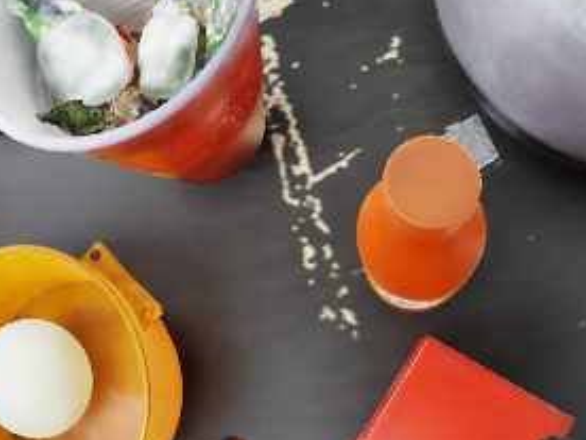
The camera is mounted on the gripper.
- Between the point at [264, 41] and the small orange bottle located at [389, 262], what's closest to the camera?
- the small orange bottle located at [389, 262]
- Between the point at [444, 256] and the point at [240, 90], what's closest to the camera?
- the point at [444, 256]
- Between the point at [304, 143] and the point at [442, 347], what's closest to the camera?
- the point at [442, 347]
